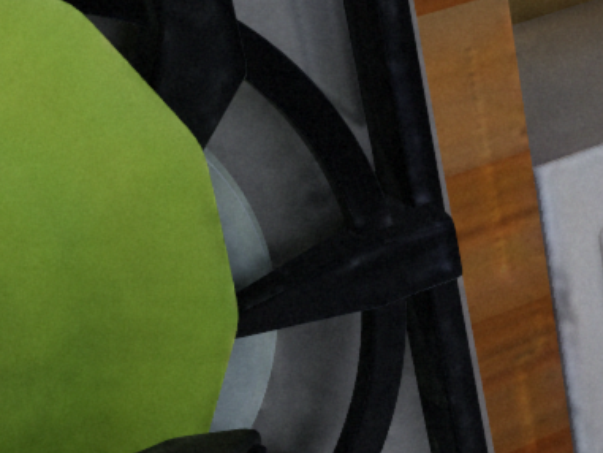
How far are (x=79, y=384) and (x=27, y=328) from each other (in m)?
0.011

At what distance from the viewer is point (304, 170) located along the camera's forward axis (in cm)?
22.2

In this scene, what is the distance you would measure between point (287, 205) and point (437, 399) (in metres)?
0.043

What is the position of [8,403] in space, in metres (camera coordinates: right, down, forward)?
(-0.038, 0.023, 0.189)

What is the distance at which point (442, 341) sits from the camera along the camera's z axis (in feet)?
0.743

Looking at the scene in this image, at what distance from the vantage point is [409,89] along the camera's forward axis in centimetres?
21.2

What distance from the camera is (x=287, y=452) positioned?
0.769 feet

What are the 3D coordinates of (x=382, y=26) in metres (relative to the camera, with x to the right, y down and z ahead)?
(0.012, -0.030, 0.208)

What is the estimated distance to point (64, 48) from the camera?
0.583 ft

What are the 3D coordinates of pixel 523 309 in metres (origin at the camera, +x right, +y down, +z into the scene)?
(0.041, 0.016, 0.260)

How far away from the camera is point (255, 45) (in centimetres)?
19.7

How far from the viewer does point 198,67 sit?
7.45 inches

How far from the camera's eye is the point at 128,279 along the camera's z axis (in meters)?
0.191

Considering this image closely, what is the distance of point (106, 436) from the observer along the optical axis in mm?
194
